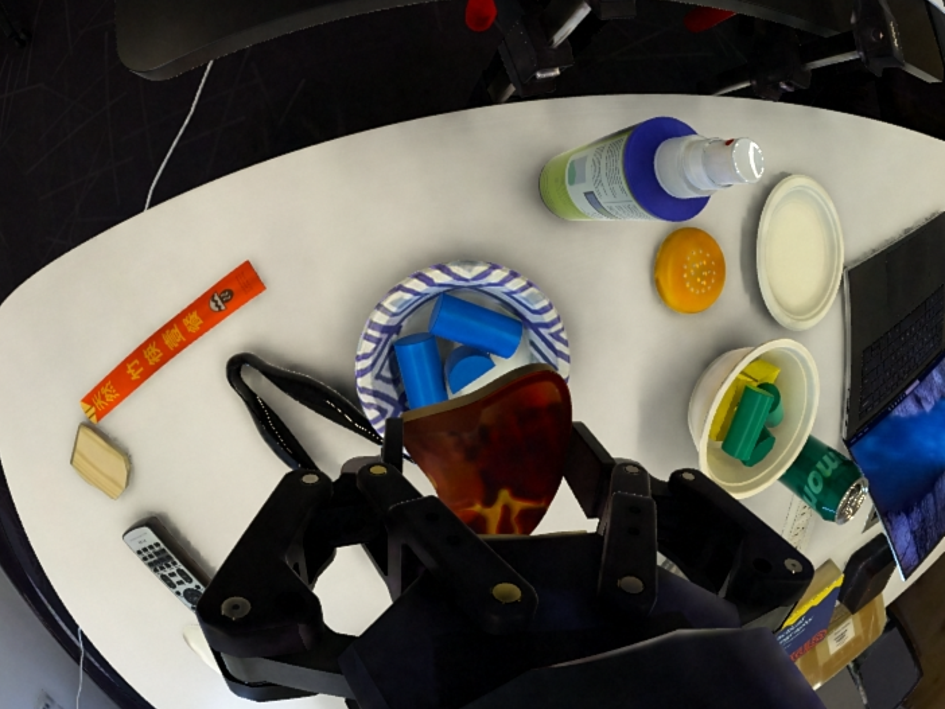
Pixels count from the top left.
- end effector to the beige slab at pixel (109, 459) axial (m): 0.148
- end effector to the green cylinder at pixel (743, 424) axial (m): 0.106
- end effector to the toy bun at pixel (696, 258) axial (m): 0.143
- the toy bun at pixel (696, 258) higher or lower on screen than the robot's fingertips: higher
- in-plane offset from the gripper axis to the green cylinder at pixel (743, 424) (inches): 9.7 right, 2.2 down
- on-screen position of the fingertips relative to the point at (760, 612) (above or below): above
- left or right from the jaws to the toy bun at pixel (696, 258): right
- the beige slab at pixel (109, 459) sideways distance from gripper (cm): 31.4 left
